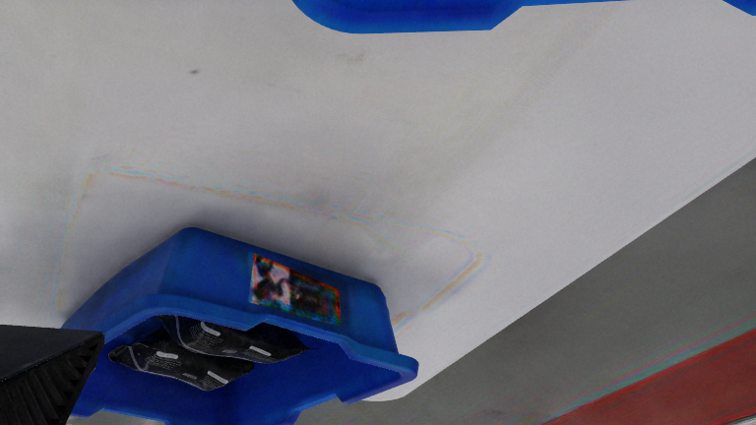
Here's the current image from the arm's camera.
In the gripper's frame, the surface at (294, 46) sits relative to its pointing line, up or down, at five centimetres up.
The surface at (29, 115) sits thirty-three centimetres from the gripper's fingertips.
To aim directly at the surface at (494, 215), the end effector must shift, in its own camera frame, down.
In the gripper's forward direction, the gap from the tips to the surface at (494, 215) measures forty-two centimetres.
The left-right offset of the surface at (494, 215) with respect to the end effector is nine centimetres to the right.
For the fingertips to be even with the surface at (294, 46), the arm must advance twenty-five centimetres.
